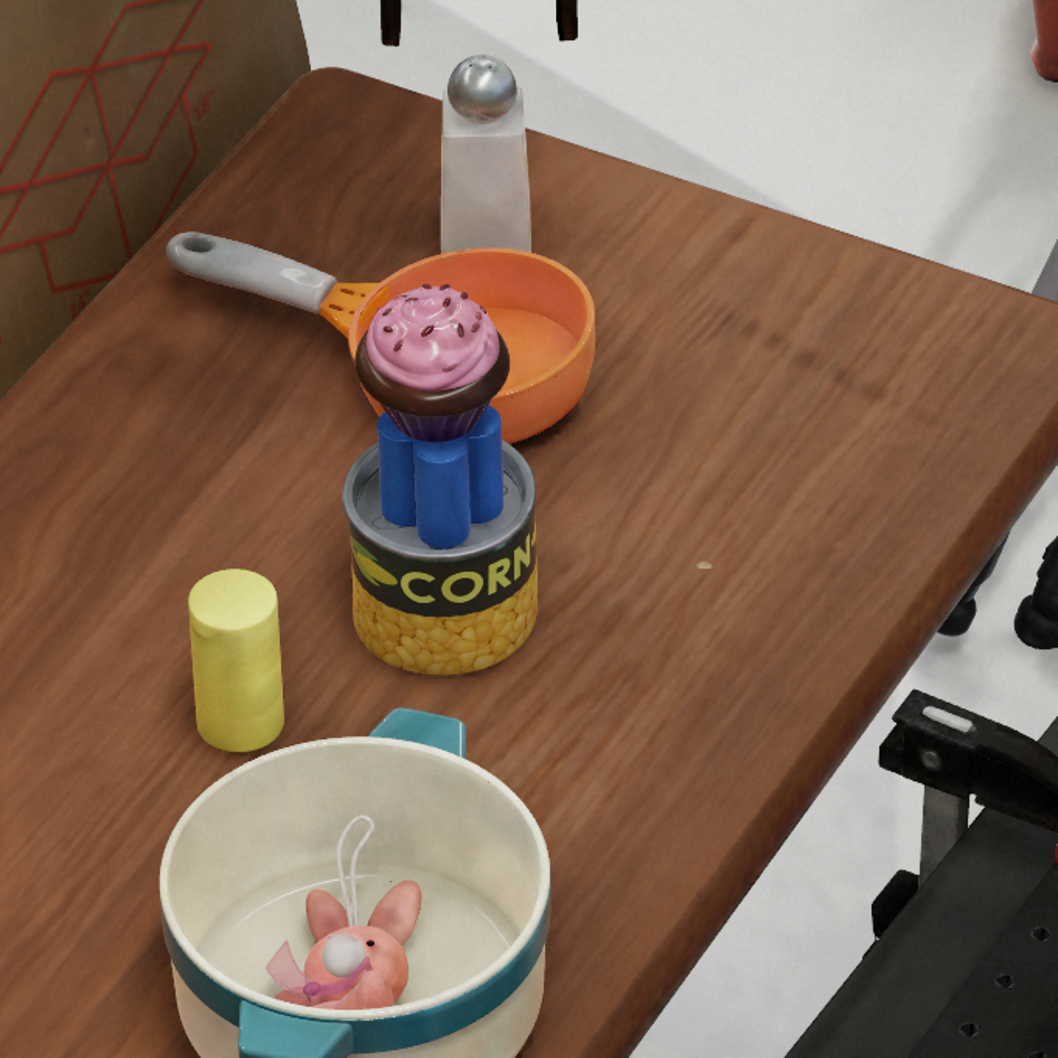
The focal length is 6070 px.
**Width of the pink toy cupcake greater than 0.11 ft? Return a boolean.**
True

